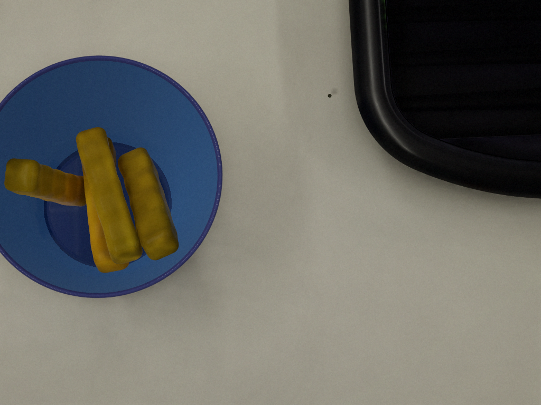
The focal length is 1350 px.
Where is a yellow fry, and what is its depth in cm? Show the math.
Pixel: (112, 215)
Endpoints: (94, 200), (122, 191)
Span in pixels = sqrt((122 - 94)**2 + (200 - 191)**2) = 29 px
True span ~ 1.0 cm
Distance from the camera = focal length * true span / span in pixels = 1350 * 1.0 / 29 = 46.6 cm
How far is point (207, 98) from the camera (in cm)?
51.3
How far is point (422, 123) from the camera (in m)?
0.517
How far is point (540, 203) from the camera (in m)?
0.519
